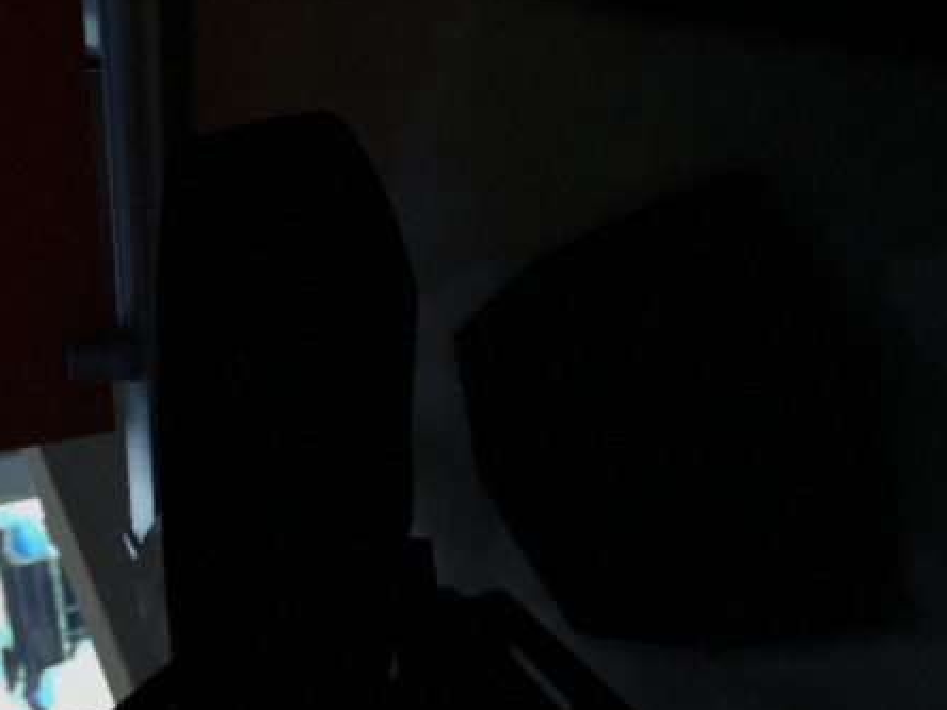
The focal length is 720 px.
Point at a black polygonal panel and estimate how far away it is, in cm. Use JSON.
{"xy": [730, 438], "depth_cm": 26.1}
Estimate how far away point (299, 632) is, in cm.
13.0
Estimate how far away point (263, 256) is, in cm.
14.1
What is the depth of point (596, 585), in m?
0.333
